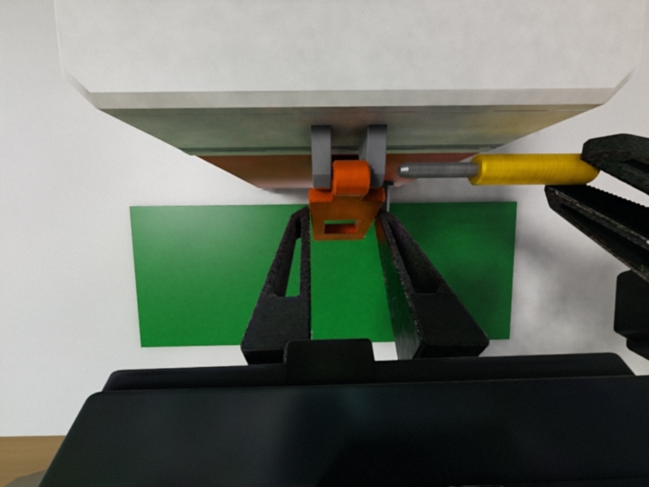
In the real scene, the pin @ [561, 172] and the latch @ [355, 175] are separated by 3.2 inches, point to point.
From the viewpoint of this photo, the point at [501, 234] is 10.7 inches away.
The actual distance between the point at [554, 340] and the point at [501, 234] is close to 5.5 inches.
